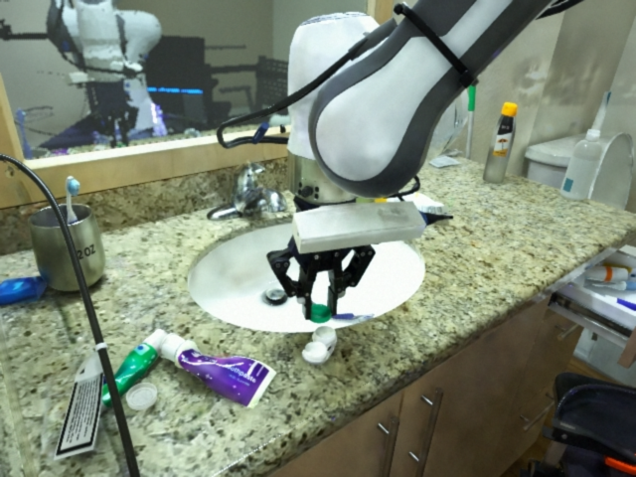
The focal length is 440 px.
What's the range from the camera to the purple toothpaste tube at pixel <221, 378>, in centimetres?
48.1

Figure out whether the black power cord at pixel <86, 424> or the translucent bottle at pixel <579, 161> is nearer the camera.
black power cord

Say the depth of point <608, 36>. (in centimetres)
173.8

How far from the camera would you say point <480, 90> is, in centimetres?
136.3

Let me know the depth of point <539, 466>. (in centimetres)
61.1

